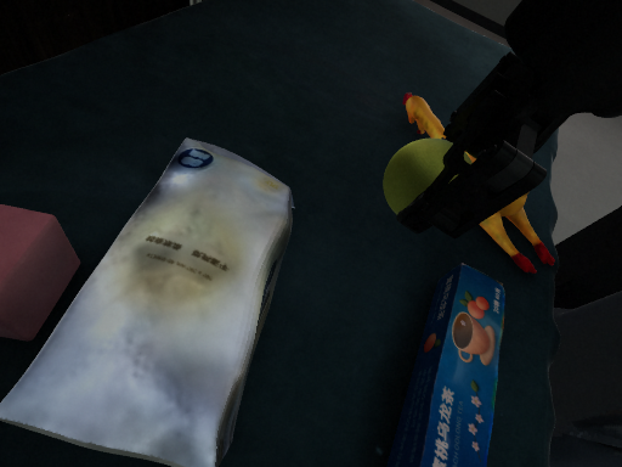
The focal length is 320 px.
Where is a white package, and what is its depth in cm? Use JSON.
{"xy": [207, 282], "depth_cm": 18.4}
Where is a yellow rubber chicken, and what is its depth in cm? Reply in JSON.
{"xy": [516, 214], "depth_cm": 44.1}
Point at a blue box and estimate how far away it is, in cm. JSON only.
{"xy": [468, 386], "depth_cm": 25.9}
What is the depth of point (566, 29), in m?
0.131
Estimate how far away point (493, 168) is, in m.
0.146
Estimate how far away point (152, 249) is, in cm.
19.0
